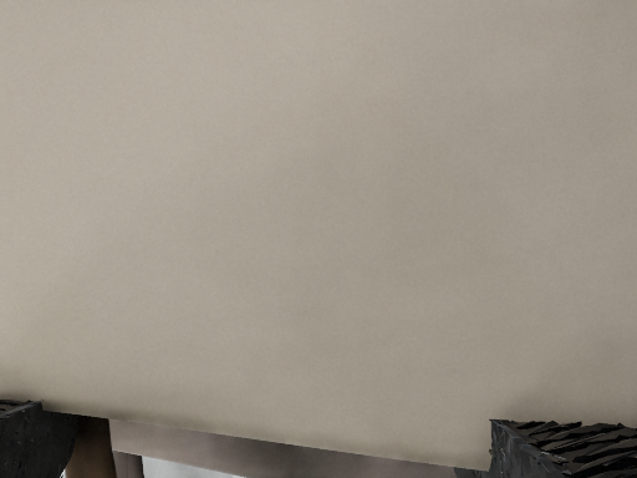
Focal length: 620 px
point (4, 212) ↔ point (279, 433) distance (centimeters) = 6
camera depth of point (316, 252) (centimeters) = 10
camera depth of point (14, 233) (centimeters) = 11
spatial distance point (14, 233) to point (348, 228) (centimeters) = 6
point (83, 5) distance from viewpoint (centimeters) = 12
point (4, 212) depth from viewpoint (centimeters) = 11
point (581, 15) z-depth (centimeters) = 10
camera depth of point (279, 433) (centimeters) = 9
